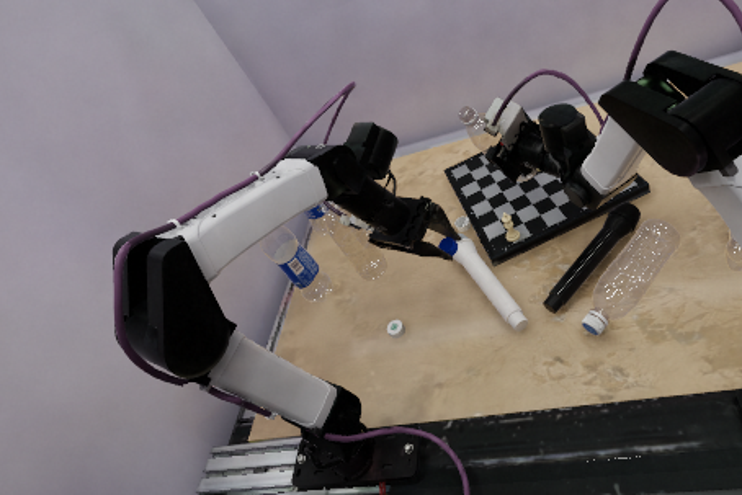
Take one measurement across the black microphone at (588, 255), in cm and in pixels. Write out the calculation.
True size ≈ 23.3 cm
Edges: (543, 305), (635, 206)
Size in pixels = sqrt((635 - 543)^2 + (305 - 206)^2) = 135 px
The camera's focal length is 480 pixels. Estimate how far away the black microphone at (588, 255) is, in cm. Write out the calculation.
Depth = focal length * true size / size in pixels = 480 * 23.3 / 135 = 82.8 cm
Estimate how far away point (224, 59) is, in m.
1.12
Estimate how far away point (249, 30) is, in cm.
110.3
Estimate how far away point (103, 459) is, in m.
0.66
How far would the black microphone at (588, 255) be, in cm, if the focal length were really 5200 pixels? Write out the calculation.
Depth = focal length * true size / size in pixels = 5200 * 23.3 / 135 = 897.5 cm
